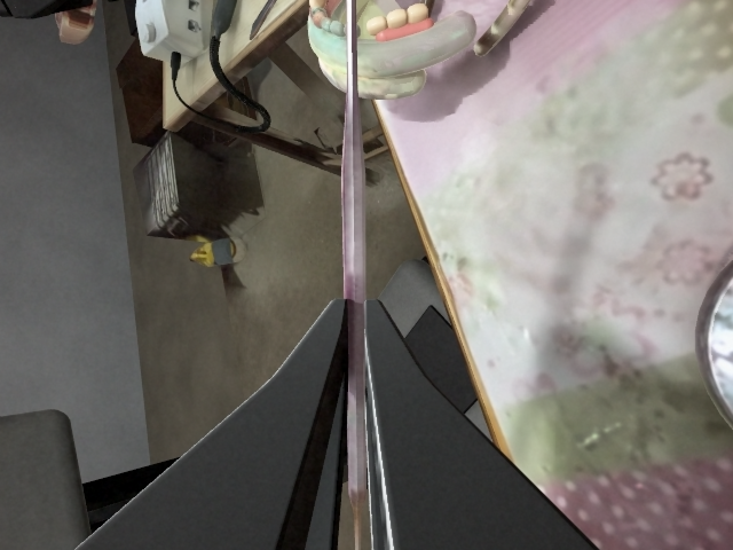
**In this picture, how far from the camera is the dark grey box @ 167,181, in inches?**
58.0

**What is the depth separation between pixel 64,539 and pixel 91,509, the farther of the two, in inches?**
5.4

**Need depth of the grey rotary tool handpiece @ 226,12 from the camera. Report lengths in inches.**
24.8

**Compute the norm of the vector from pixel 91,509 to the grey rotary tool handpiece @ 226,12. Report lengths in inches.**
28.0

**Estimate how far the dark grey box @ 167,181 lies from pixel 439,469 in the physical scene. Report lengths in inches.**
64.7

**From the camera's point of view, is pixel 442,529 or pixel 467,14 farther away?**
pixel 467,14

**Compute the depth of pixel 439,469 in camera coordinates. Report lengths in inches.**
1.5

